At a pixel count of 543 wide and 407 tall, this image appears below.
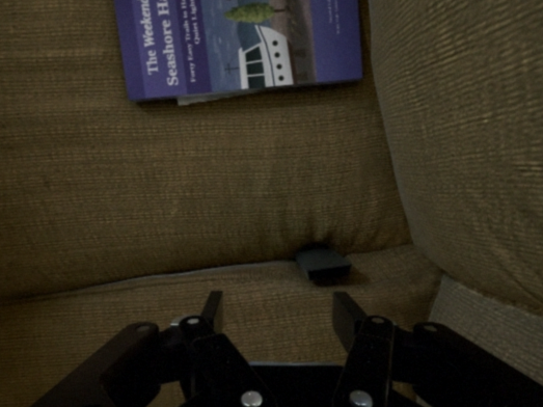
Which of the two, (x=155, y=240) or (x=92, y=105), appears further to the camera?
(x=155, y=240)

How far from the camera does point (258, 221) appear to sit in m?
0.333

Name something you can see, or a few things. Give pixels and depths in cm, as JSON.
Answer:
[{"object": "dark grey remote", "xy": [317, 268], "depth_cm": 30.1}]

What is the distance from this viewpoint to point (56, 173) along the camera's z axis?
297 mm

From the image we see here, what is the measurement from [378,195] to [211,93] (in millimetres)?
210

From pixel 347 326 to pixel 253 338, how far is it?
7.84 inches

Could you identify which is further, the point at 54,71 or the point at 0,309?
the point at 0,309

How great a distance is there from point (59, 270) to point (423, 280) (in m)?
0.398

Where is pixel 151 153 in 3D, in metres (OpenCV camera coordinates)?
(-0.126, -0.053, 0.303)

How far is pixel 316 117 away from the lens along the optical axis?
12.23 inches

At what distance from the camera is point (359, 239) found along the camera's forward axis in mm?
353

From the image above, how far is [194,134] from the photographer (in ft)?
0.995

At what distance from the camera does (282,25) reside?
0.919 feet

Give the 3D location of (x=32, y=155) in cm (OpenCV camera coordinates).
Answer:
(-24.5, -5.0, 29.1)

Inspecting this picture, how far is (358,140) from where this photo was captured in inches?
12.62

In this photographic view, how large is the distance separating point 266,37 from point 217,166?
13.4 centimetres

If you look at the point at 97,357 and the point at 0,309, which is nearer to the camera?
the point at 97,357

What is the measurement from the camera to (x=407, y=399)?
0.083 metres
